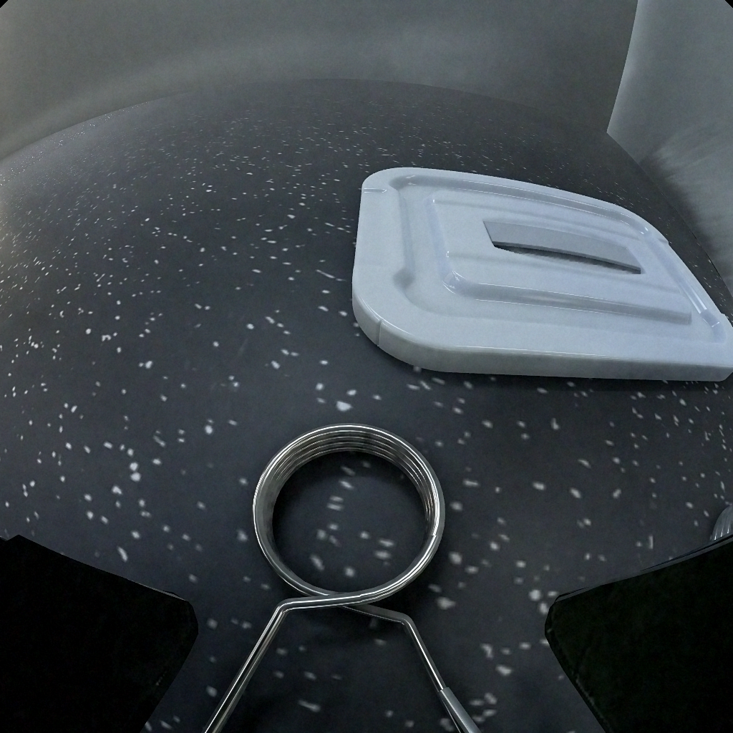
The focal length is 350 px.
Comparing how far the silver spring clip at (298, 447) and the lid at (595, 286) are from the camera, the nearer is the silver spring clip.
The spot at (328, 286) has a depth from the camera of 183 mm.
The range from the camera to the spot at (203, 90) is 880 mm.
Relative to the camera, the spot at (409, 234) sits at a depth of 200 mm.
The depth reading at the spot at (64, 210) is 289 mm.
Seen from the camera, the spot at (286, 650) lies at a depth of 83 mm.
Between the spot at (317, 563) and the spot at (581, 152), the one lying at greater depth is the spot at (581, 152).
